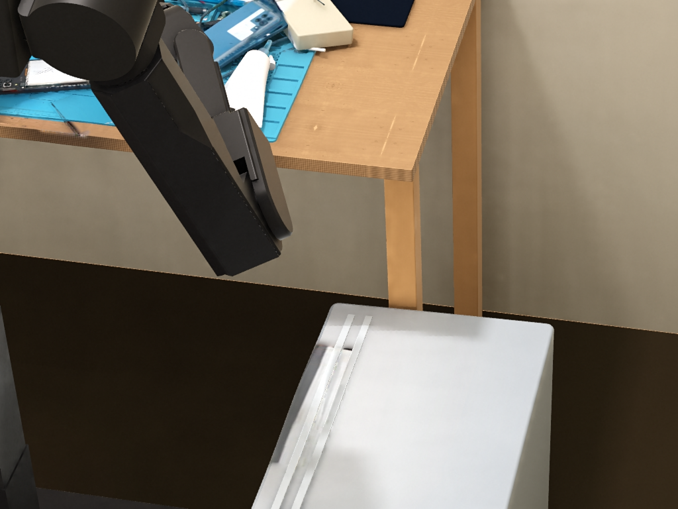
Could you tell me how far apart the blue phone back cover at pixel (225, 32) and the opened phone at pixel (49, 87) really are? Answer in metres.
~0.26 meters
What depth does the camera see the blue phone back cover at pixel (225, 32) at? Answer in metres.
~3.16 meters
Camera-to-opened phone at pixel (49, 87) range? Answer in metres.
~3.10 meters
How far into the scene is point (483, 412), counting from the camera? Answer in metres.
~2.96 meters
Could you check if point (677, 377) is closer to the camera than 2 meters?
no
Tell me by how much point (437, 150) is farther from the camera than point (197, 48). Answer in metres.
~0.85 meters
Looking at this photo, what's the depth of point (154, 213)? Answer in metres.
~3.83 meters
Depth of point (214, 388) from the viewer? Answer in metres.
~3.68 meters
